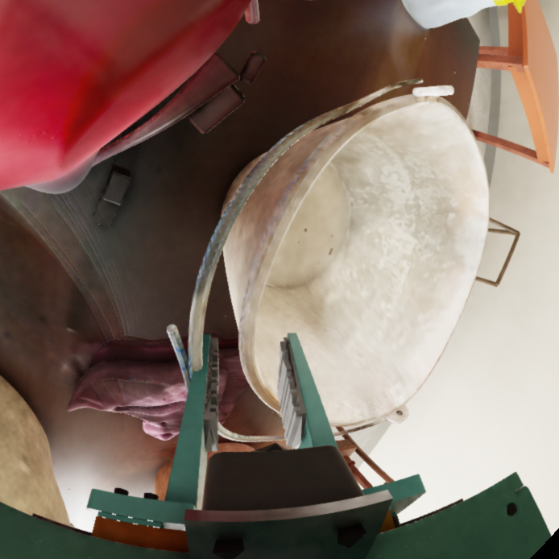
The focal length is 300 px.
The straight-line distance between pixel (323, 75) and the white spray bottle seen at (435, 8) is 25.0 cm.
In camera coordinates, pixel (323, 75) has a depth of 27.6 cm.
The distance from the camera to the white spray bottle seen at (435, 8) is 26.5 cm.
The distance between the lens and pixel (27, 275) is 20.4 cm.
Seen from the camera, of the weathered grey-beige bucket seen at (378, 306) and pixel (457, 203) the further one is the weathered grey-beige bucket seen at (378, 306).
